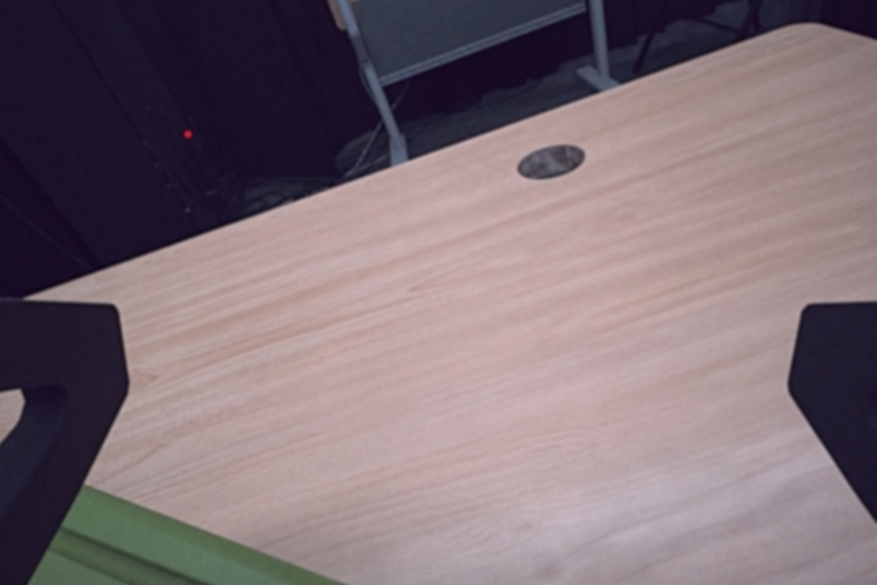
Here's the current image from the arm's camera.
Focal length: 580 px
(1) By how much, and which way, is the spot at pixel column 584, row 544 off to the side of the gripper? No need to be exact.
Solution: Roughly 2 in right for the spot at pixel column 584, row 544.
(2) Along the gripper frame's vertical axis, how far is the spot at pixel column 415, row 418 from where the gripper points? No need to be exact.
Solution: In the gripper's own frame, the vertical correction needed to align with the spot at pixel column 415, row 418 is 4 in down.
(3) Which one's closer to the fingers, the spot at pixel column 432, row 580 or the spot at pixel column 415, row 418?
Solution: the spot at pixel column 432, row 580
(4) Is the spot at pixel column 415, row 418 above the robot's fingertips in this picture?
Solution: No.
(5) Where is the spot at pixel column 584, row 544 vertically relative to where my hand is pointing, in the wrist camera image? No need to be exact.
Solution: Offset is 5 in down.
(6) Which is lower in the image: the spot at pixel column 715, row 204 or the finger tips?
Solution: In the image, the finger tips appear lower than the spot at pixel column 715, row 204.
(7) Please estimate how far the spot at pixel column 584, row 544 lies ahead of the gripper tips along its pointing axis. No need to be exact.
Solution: The spot at pixel column 584, row 544 is 4 in ahead.
